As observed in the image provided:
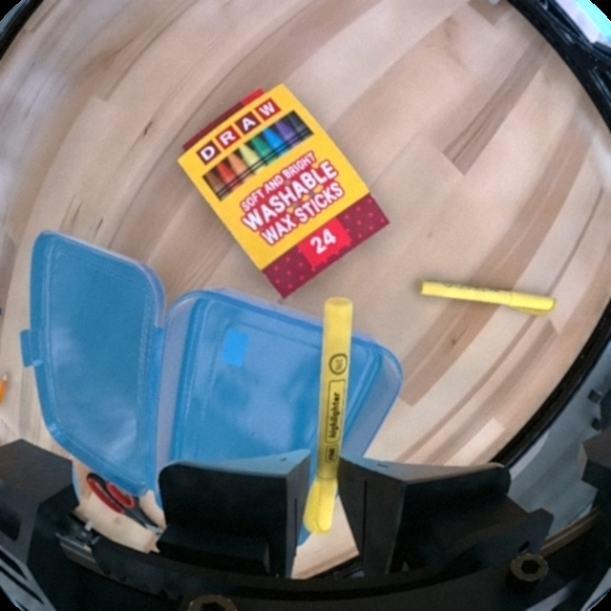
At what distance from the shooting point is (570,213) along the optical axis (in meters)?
0.168

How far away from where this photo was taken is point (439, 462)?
22.6 cm

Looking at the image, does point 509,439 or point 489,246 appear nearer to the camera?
point 489,246

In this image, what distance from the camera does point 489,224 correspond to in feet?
0.562

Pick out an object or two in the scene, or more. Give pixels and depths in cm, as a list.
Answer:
- yellow crayon box [306, 175]: 13.5 cm
- yellow marker [454, 293]: 17.4 cm

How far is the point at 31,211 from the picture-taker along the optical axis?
156 millimetres

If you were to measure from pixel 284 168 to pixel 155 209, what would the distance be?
93 mm

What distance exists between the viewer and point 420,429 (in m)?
0.213

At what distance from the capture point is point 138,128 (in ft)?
0.485

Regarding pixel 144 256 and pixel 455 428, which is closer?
pixel 144 256

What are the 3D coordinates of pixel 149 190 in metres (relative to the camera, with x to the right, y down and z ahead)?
(-0.103, -0.076, 0.160)

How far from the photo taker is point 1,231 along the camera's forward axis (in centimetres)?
15.7

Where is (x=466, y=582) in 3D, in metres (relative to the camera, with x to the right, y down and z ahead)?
(0.021, 0.036, 0.020)

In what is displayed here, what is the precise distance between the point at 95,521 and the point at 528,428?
0.581 meters

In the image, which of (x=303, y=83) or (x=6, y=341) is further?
(x=6, y=341)

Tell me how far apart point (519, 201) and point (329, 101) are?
15.7 centimetres

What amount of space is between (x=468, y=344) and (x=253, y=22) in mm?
286

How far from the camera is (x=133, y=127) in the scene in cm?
14.7
